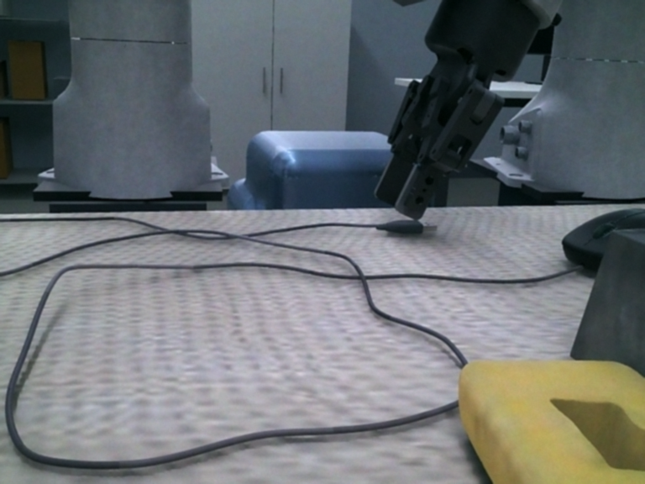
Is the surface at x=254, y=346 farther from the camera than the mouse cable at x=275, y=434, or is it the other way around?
surface at x=254, y=346

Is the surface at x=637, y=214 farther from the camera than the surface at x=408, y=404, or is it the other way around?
surface at x=637, y=214

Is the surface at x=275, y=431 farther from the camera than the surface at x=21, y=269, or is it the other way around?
surface at x=21, y=269

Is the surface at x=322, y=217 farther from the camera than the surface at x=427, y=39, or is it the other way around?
surface at x=322, y=217

